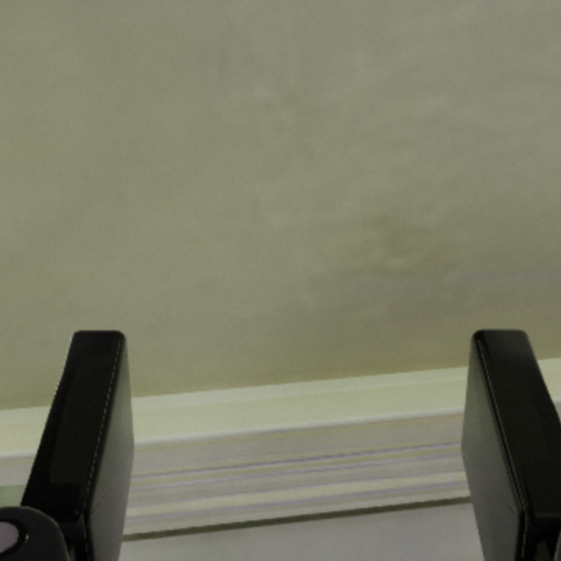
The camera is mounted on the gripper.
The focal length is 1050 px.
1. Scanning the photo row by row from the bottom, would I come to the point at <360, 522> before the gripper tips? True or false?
True.
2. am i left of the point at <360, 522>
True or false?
True.
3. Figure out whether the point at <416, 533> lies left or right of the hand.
Right.
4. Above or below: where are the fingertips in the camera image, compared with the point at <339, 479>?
Above.
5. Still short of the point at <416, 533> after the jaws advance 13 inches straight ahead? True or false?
False.
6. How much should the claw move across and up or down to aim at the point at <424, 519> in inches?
Right 1.9 inches, down 6.6 inches.
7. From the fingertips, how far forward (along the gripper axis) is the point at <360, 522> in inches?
6.1 inches.
